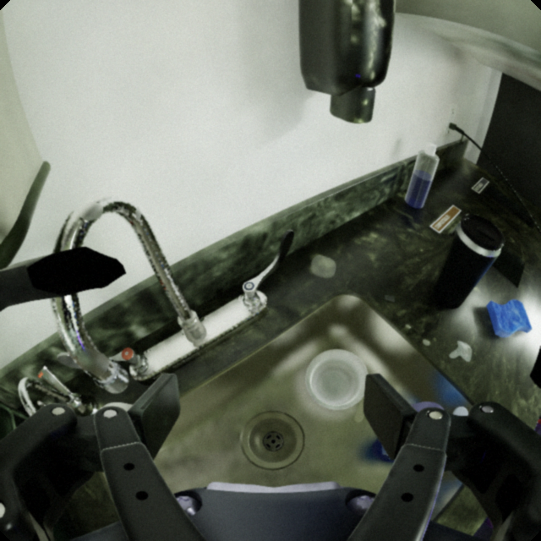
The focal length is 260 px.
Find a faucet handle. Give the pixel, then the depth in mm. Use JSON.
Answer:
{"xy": [247, 286], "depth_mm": 377}

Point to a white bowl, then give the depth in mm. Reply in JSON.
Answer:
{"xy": [330, 383], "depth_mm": 464}

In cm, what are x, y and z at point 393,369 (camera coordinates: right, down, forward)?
(24.1, 19.5, 44.3)

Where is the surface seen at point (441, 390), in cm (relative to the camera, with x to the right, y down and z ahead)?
(29.6, 20.7, 34.5)

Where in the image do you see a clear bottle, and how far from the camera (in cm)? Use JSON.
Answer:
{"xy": [420, 182], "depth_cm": 54.7}

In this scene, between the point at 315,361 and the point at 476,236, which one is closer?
the point at 476,236

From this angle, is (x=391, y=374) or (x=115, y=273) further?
(x=391, y=374)

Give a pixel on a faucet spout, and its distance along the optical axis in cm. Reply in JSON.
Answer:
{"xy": [99, 200], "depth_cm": 14.2}

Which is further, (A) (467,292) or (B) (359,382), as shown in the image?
(B) (359,382)

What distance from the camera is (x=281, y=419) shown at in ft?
1.434

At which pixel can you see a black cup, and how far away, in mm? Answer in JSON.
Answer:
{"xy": [462, 265], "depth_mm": 331}

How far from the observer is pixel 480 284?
433 millimetres

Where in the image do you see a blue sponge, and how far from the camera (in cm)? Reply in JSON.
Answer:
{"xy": [510, 319], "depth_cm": 35.0}

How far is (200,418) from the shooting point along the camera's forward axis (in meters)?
0.418

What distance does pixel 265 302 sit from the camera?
1.341 feet

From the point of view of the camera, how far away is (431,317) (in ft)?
1.298

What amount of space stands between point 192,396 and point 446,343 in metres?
0.430

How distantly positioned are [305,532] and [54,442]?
7.7 centimetres

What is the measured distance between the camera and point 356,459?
1.210ft

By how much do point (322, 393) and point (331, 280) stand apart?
0.721 ft

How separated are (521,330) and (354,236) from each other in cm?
43.8

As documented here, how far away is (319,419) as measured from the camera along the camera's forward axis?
430 mm

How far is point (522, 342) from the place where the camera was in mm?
330
